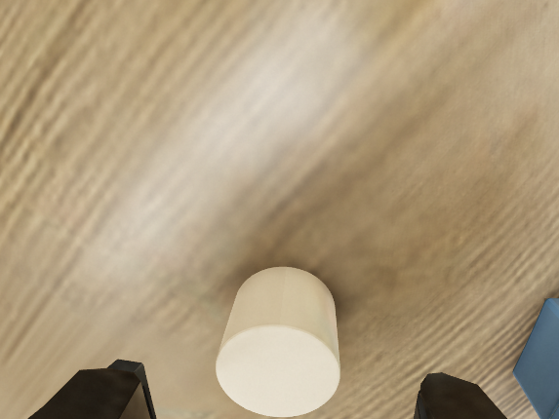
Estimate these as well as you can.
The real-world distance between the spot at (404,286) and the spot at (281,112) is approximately 5.9 cm.
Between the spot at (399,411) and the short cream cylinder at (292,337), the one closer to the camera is the short cream cylinder at (292,337).
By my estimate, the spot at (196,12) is 10.2 cm from the camera.
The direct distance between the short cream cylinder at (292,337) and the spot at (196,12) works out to 8.0 cm.
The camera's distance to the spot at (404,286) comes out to 12.2 cm.
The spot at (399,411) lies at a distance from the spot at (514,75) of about 11.2 cm.
